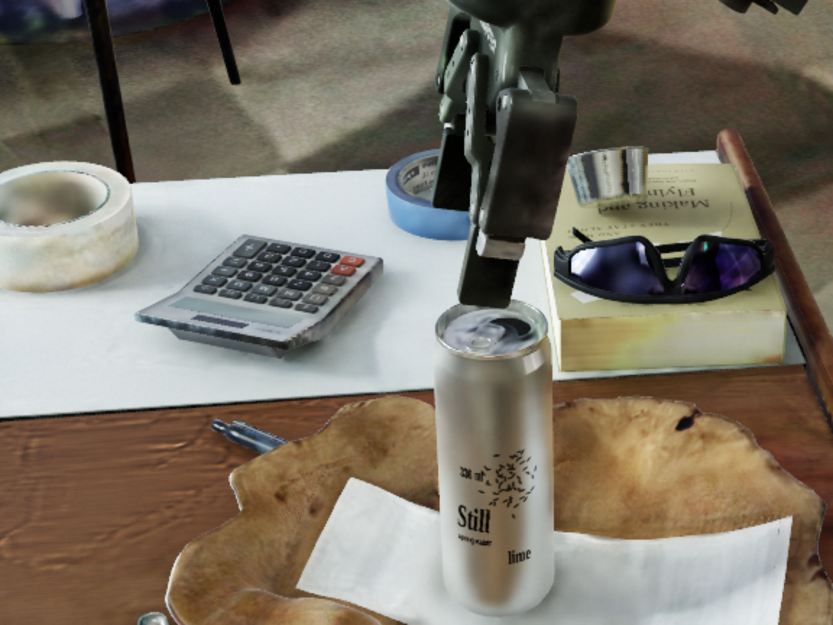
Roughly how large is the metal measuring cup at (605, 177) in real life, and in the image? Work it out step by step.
Real size ≈ 4.9 cm
Endpoints: (571, 182), (647, 172)
Size in pixels = √((647 - 571)² + (182 - 172)²) = 77 px
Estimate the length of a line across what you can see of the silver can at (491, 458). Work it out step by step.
Real size ≈ 5.5 cm
Endpoints: (438, 459), (553, 457)
Size in pixels = √((553 - 438)² + (459 - 457)²) = 115 px
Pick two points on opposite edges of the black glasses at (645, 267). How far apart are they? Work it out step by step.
Real size ≈ 13.3 cm
Endpoints: (554, 263), (770, 274)
Size in pixels = √((770 - 554)² + (274 - 263)²) = 216 px
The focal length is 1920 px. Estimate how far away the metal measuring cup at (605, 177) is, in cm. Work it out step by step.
Depth = focal length × real size / size in pixels = 1920 × 4.9 / 77 = 122.2 cm
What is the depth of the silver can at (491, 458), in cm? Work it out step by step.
Depth = focal length × real size / size in pixels = 1920 × 5.5 / 115 = 91.8 cm
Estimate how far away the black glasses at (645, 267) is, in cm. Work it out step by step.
Depth = focal length × real size / size in pixels = 1920 × 13.3 / 216 = 118.2 cm
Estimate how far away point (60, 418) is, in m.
1.122
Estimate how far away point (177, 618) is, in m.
0.898
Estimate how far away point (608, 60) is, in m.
2.545
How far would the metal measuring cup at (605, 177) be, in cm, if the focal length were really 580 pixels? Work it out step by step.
Depth = focal length × real size / size in pixels = 580 × 4.9 / 77 = 36.9 cm
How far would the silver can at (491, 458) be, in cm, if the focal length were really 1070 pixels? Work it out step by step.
Depth = focal length × real size / size in pixels = 1070 × 5.5 / 115 = 51.2 cm
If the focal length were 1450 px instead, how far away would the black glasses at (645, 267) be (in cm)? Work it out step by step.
Depth = focal length × real size / size in pixels = 1450 × 13.3 / 216 = 89.3 cm
